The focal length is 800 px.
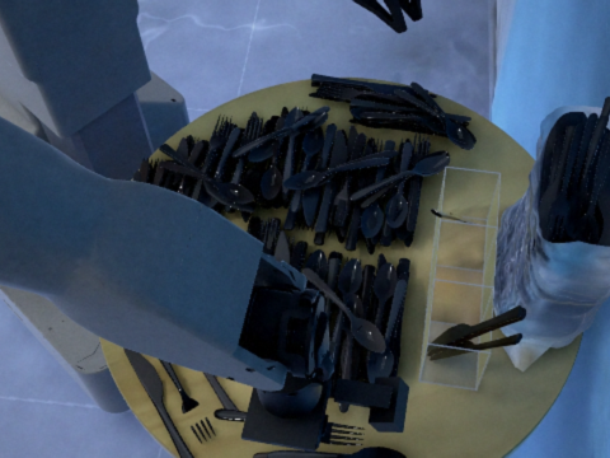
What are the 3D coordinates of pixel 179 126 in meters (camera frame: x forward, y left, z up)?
(1.585, 0.247, 0.202)

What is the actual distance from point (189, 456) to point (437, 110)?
538 millimetres

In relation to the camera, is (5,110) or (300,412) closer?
(300,412)

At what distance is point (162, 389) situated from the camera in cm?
88.3

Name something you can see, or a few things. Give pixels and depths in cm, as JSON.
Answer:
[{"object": "clear organizer", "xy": [465, 252], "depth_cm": 92.6}]

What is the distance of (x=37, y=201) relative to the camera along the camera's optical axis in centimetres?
49.4

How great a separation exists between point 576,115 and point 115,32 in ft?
2.000

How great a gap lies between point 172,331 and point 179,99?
3.567ft

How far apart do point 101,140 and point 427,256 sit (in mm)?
543

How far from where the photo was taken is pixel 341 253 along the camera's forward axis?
0.971 metres

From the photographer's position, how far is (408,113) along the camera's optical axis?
1.077 metres

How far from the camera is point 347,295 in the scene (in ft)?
3.019

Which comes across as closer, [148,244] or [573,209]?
[148,244]

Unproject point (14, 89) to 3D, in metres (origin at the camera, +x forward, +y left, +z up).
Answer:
(1.148, 0.415, 0.199)

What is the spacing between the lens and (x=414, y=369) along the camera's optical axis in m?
0.889

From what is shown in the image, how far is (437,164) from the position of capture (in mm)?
1018

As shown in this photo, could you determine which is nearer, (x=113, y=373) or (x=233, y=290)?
(x=233, y=290)

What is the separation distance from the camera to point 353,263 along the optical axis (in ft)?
3.103
